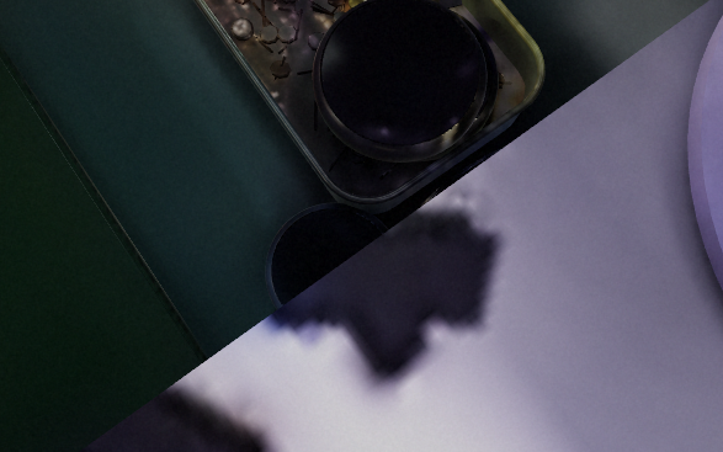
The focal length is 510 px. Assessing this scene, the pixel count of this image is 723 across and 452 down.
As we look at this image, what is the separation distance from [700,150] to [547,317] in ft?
0.07

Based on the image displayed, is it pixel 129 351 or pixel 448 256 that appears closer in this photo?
pixel 448 256

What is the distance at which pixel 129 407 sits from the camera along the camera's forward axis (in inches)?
4.76

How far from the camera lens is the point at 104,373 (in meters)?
0.12

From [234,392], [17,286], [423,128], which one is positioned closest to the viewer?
[234,392]

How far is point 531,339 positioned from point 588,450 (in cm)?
1.1

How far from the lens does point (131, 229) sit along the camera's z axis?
0.420 feet

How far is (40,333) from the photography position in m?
0.12

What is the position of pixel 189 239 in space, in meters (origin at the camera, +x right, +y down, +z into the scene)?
(-0.043, 0.003, 0.127)

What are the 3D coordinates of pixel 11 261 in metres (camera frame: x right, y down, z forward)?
(-0.086, 0.009, 0.128)

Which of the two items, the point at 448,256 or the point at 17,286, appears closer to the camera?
the point at 448,256

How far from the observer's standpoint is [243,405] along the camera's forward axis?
47mm

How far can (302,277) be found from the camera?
116mm

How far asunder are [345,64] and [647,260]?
0.07 m

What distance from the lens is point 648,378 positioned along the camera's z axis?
47mm

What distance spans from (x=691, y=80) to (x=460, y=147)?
0.06 metres

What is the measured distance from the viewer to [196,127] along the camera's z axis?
0.13m

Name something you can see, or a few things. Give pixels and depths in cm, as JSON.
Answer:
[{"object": "black disc", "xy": [397, 48], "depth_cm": 10.8}]
